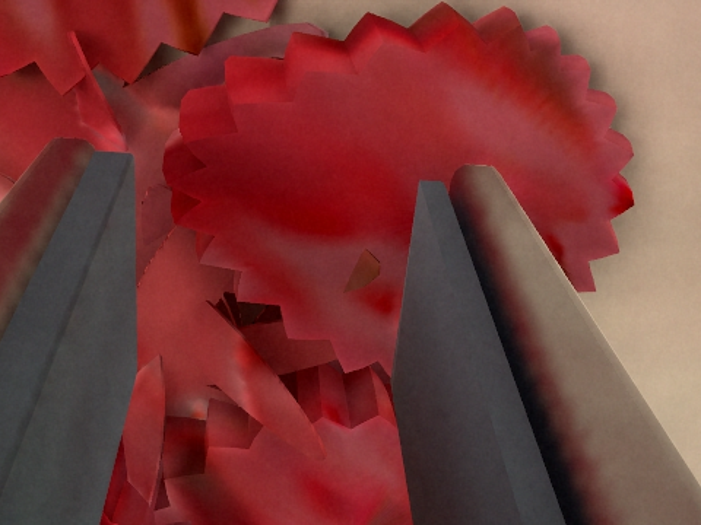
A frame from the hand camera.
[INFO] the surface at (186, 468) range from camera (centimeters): 11.3
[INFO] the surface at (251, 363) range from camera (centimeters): 10.3
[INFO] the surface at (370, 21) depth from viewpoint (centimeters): 8.6
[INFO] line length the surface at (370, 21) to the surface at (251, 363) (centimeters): 4.0
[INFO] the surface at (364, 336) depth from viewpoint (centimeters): 10.0
